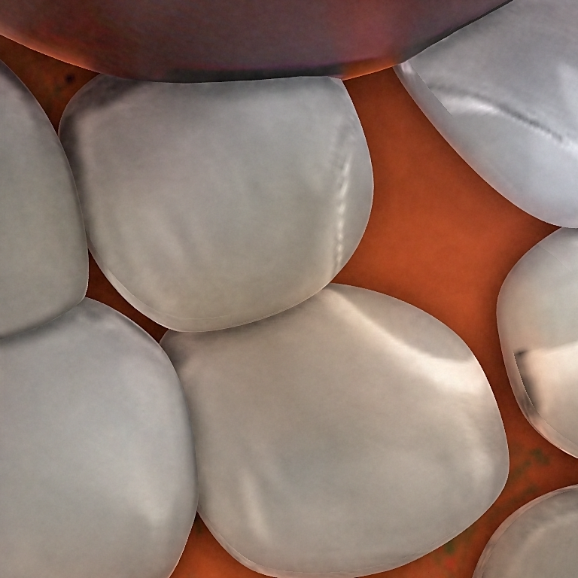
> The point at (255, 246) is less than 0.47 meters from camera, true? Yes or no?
yes
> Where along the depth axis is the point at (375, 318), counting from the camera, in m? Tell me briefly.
Somewhere near 0.390 meters.
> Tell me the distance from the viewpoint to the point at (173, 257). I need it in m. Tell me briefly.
Roughly 0.377 meters.
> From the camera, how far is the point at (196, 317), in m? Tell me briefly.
Estimated at 0.380 meters.
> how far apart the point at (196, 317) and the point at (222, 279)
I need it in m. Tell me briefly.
About 0.013 meters.
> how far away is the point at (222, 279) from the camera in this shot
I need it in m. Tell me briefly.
Somewhere near 0.375 meters.
